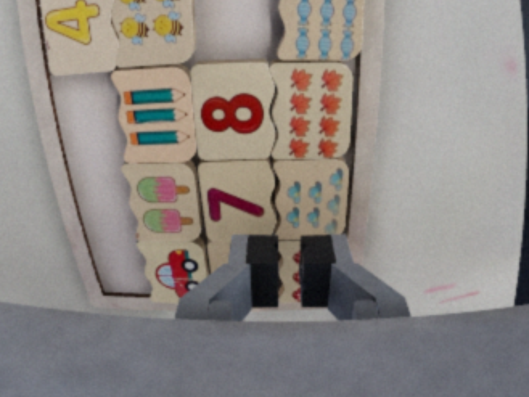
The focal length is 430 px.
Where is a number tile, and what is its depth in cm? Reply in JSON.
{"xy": [225, 206], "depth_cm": 16.4}
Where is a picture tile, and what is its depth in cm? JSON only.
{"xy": [147, 31], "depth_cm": 13.3}
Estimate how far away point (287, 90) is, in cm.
14.4
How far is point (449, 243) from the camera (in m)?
0.187
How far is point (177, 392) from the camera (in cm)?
7.1
